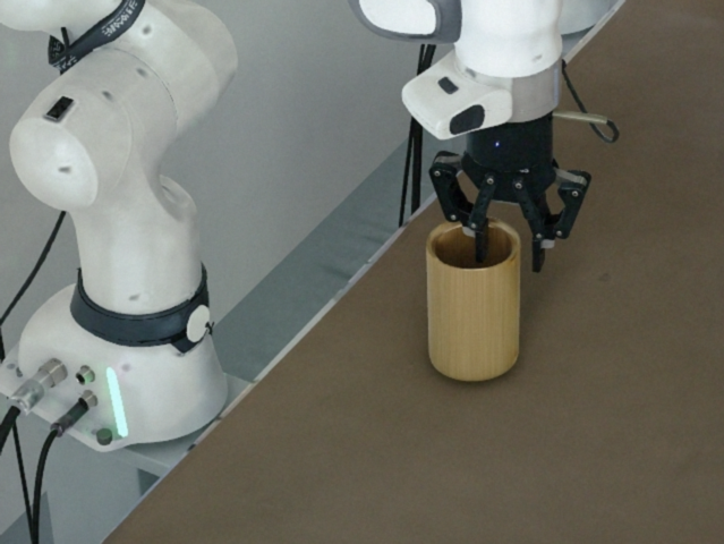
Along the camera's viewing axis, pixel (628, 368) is 2.32 m out.
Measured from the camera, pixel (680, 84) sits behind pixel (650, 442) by 0.44 m.
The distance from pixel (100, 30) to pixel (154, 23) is 0.05 m.
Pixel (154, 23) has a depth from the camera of 2.23 m.
